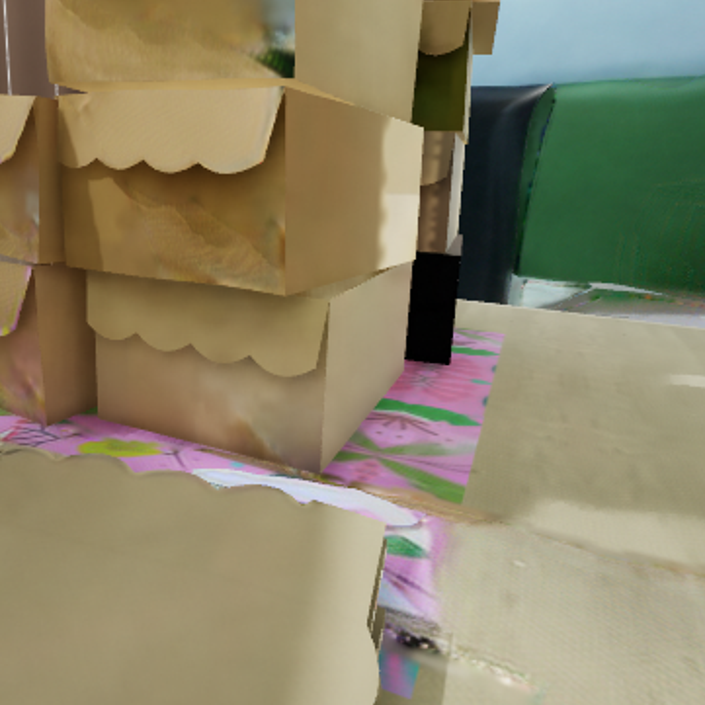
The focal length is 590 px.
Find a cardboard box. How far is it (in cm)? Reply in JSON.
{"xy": [260, 227], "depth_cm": 20.0}
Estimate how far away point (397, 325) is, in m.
0.323
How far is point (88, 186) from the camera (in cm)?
23.7
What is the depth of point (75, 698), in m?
0.102
